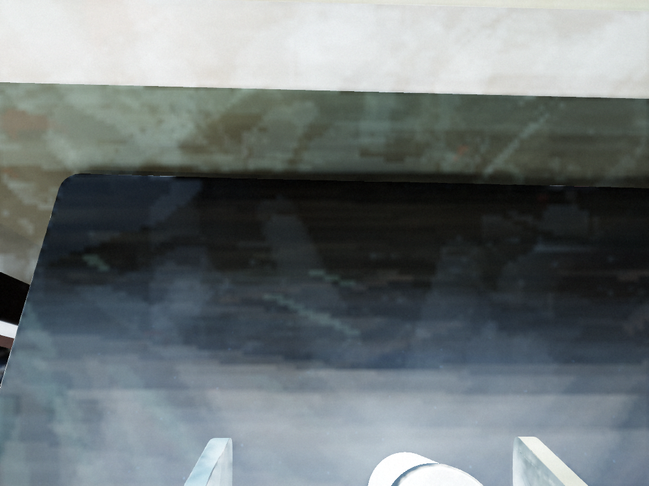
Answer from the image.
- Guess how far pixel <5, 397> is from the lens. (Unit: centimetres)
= 26.4
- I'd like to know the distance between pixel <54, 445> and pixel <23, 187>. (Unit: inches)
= 8.3
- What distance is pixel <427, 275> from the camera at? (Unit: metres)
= 0.289
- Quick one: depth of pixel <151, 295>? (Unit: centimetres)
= 28.6
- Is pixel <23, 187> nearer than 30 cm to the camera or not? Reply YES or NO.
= NO
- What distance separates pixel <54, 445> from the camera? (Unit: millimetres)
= 255
